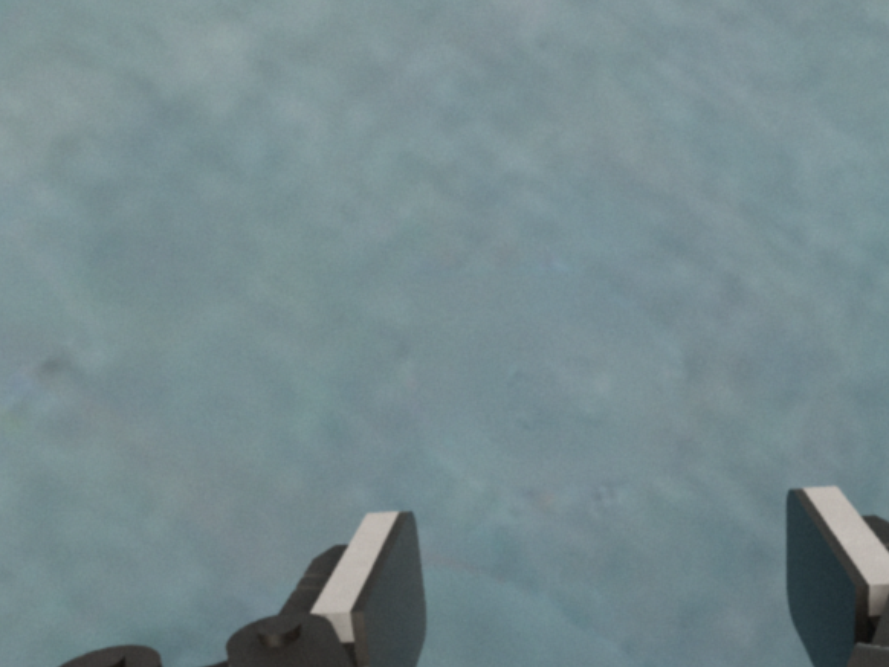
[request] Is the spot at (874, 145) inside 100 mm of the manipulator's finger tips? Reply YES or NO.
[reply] NO
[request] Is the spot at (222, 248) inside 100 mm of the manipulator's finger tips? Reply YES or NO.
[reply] NO
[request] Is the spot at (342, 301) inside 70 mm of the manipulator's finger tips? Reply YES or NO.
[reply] NO
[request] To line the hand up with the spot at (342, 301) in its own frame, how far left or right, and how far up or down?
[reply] left: 68 mm, up: 20 mm
